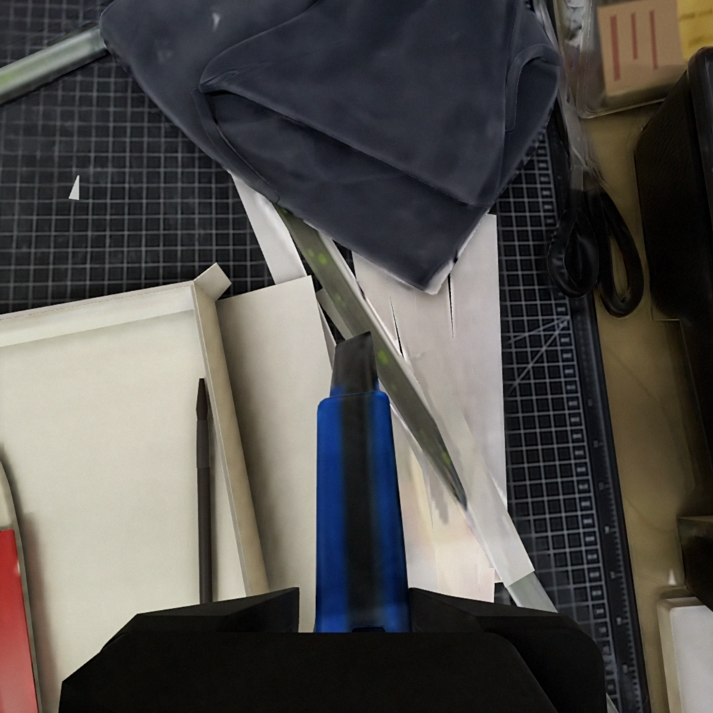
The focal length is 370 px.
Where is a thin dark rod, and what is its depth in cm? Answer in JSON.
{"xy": [206, 591], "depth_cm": 18.6}
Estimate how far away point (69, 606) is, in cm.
18.6
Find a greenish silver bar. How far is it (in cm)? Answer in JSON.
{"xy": [61, 65], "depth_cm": 22.3}
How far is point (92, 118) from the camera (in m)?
0.222
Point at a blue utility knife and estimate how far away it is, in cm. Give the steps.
Pixel: (372, 575)
Opposite edges: (316, 481), (398, 481)
Size in pixels = 398 - 316 = 82 px
Real size ≈ 2.8 cm
Distance from the camera = focal length · real size / size in pixels = 370 · 2.8 / 82 = 12.6 cm
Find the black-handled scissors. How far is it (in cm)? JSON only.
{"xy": [571, 138], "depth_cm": 24.7}
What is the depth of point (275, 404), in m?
0.206
